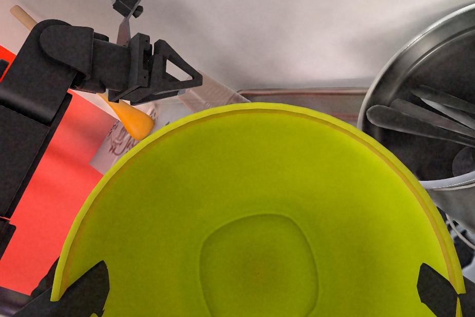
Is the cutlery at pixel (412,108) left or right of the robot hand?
right
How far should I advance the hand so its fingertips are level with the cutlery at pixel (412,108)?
9.5 inches
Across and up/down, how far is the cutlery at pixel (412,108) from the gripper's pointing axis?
right by 5.4 inches, down by 2.4 inches
